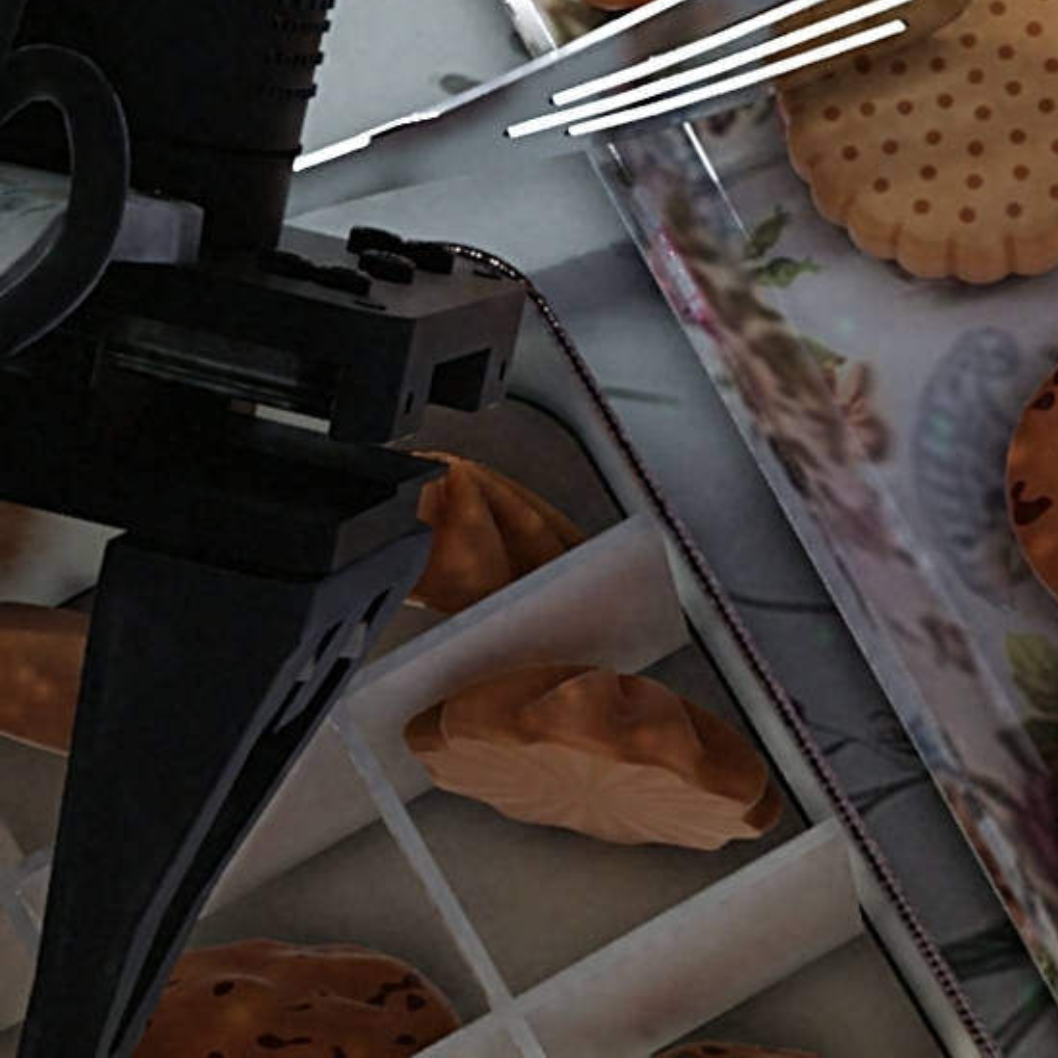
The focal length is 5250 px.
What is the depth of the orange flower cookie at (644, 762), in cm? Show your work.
Actual size ~ 4.5 cm
Edges: (421, 711), (780, 793)
Size in the image = sqrt((780 - 421)**2 + (793 - 711)**2) = 368 px
Distance = focal length * actual size / size in the image = 5250 * 4.5 / 368 = 64.2 cm
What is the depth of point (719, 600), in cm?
62.3
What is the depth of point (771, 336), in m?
0.684
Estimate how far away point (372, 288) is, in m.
0.539
